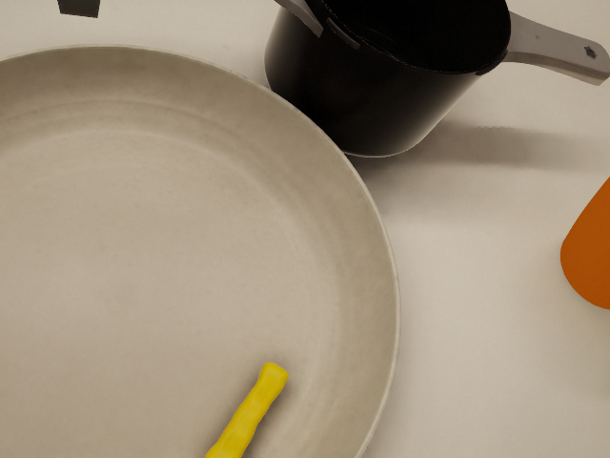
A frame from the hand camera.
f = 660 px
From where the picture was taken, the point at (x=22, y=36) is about 36.3 cm away.
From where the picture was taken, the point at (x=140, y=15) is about 38.9 cm away.
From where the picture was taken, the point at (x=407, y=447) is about 30.8 cm away.
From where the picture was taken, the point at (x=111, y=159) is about 33.5 cm away.
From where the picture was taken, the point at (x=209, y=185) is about 34.1 cm away.
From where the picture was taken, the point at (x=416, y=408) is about 31.8 cm away.
